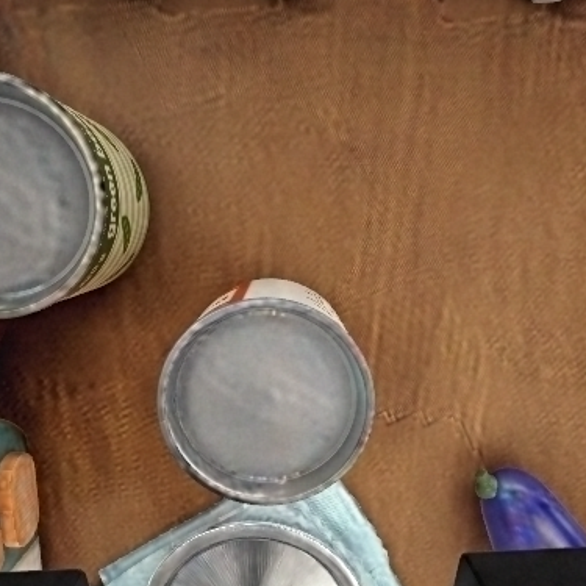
How far are pixel [27, 396] and the light blue cloth located at [355, 544] from each other? [cm] Answer: ~15.5 cm
What depth does the camera see pixel [175, 421] at? [cm] Answer: ~15.7 cm
Depth of pixel [371, 44] from the viewer? [cm] Answer: ~19.4 cm
Ranking pixel [421, 435] and the green striped can located at [127, 216] by distance from the camera, which comes out farther? Answer: pixel [421, 435]
Distance of the light blue cloth located at [355, 544] from the lens? [cm] Answer: ~21.8 cm
Which is closer: pixel [13, 180], pixel [27, 396]? Answer: pixel [13, 180]
If I'm looking through this camera, how far away is pixel [97, 339]? [cm] Answer: ~20.6 cm
